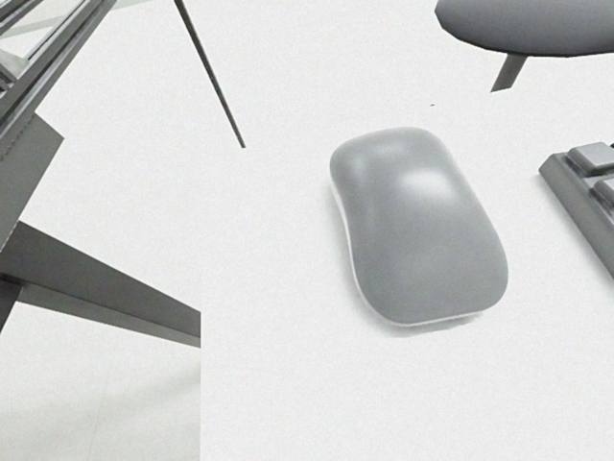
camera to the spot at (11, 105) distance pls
Somewhere near 19.6cm.
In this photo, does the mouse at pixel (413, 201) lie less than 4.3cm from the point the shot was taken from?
no
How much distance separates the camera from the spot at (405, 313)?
Somewhere near 9.5cm.
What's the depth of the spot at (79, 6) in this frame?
It's roughly 30.4cm from the lens.
